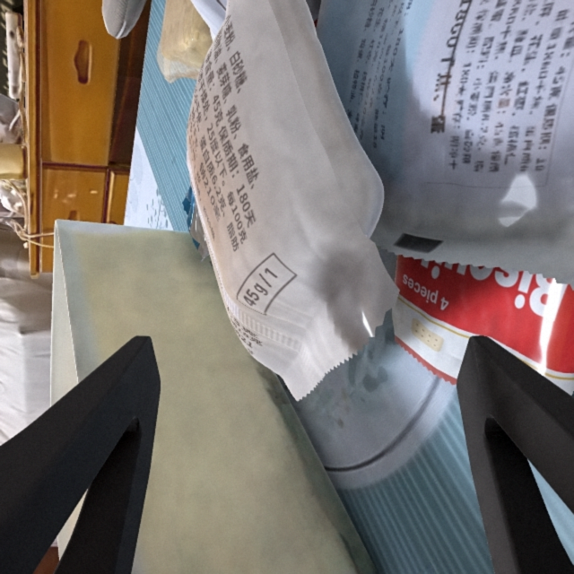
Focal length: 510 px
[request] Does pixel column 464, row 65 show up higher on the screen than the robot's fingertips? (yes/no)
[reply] Yes.
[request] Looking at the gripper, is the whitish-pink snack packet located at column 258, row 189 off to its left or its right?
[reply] Left.
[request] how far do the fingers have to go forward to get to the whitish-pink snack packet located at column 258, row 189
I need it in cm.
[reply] 3.7cm.
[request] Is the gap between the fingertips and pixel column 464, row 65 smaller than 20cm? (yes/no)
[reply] Yes.
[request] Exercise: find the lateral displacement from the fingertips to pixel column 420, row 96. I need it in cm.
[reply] Right by 2.4cm.
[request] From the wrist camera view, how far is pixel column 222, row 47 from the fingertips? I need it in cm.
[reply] 9.1cm.
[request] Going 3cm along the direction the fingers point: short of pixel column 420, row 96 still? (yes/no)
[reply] Yes.
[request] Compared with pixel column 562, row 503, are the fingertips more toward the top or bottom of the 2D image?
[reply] Top.
